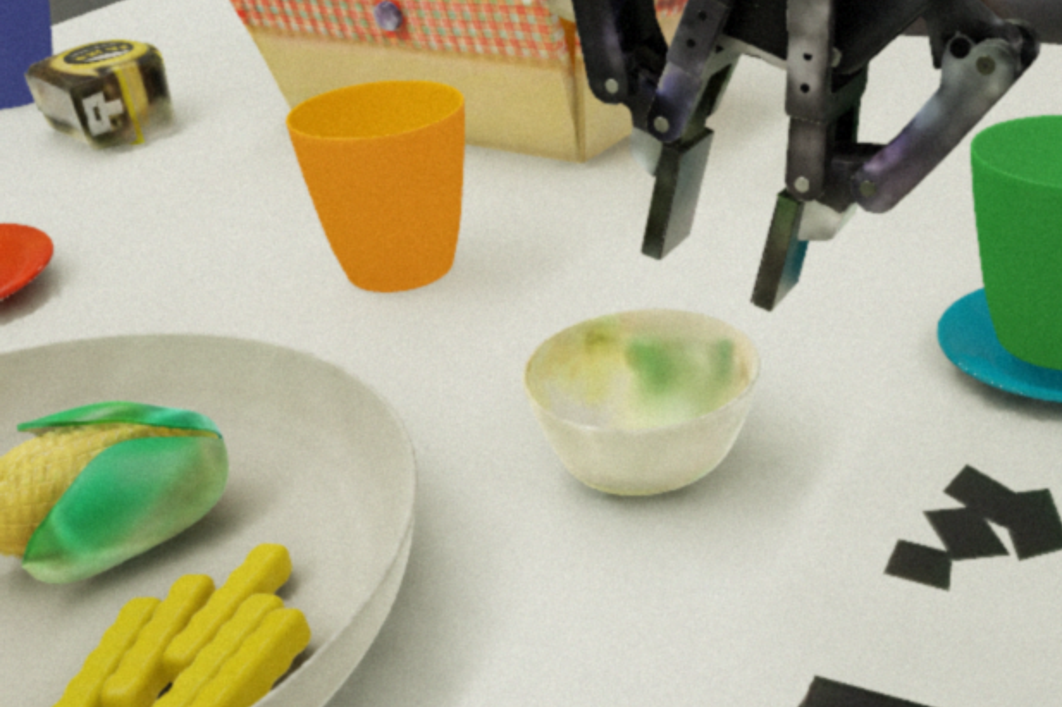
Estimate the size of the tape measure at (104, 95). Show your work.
True span: about 8.2 cm
Opposite edges: (39, 111), (168, 80)
Span in the image = sqrt((168 - 39)^2 + (111 - 80)^2) = 133 px
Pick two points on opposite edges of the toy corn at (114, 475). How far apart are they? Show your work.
True span: about 5.2 cm
Opposite edges: (114, 401), (114, 565)
Span in the image = 565 - 401 = 164 px
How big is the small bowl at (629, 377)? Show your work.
True span: about 7.7 cm
Opposite edges: (544, 433), (760, 361)
Span in the image = sqrt((760 - 544)^2 + (433 - 361)^2) = 228 px
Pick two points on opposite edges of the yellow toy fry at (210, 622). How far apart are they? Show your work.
True span: about 5.2 cm
Opposite edges: (165, 668), (285, 548)
Span in the image = sqrt((285 - 165)^2 + (668 - 548)^2) = 170 px
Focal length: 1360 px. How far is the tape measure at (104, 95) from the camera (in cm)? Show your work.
Depth = focal length * true span / span in the image = 1360 * 8.2 / 133 = 83.8 cm
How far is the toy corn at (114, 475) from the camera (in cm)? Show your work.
Depth = focal length * true span / span in the image = 1360 * 5.2 / 164 = 43.1 cm
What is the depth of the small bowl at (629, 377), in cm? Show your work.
Depth = focal length * true span / span in the image = 1360 * 7.7 / 228 = 45.9 cm
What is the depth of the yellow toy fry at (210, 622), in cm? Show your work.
Depth = focal length * true span / span in the image = 1360 * 5.2 / 170 = 41.6 cm
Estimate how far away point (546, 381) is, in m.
0.479
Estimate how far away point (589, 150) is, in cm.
74.0
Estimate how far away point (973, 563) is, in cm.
41.6
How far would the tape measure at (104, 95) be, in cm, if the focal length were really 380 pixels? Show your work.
Depth = focal length * true span / span in the image = 380 * 8.2 / 133 = 23.4 cm
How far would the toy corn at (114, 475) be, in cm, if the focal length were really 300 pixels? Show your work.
Depth = focal length * true span / span in the image = 300 * 5.2 / 164 = 9.5 cm
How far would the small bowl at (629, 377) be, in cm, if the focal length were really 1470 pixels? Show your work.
Depth = focal length * true span / span in the image = 1470 * 7.7 / 228 = 49.6 cm
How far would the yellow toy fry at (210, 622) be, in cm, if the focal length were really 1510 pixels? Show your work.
Depth = focal length * true span / span in the image = 1510 * 5.2 / 170 = 46.2 cm
